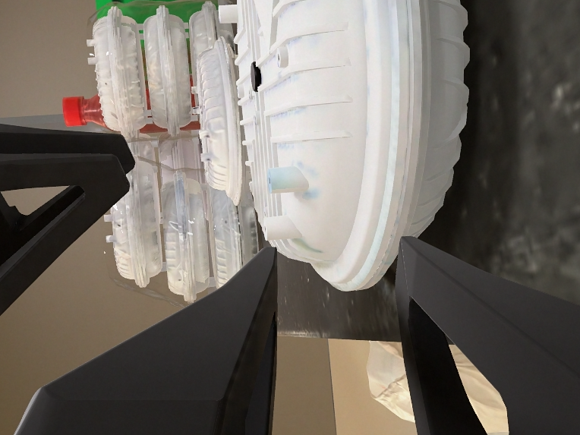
The range from the camera to the spot at (495, 319) is 2.9 inches.
From the viewpoint of this photo, the spot at (51, 154) is 8.4 inches away.
Out of the spot at (253, 321) and the spot at (370, 257), closest to the camera is the spot at (253, 321).
Out of the spot at (417, 405) and the spot at (58, 135), closest to the camera is the spot at (417, 405).
In this image, the depth of the spot at (238, 373) is roughly 2.6 inches.
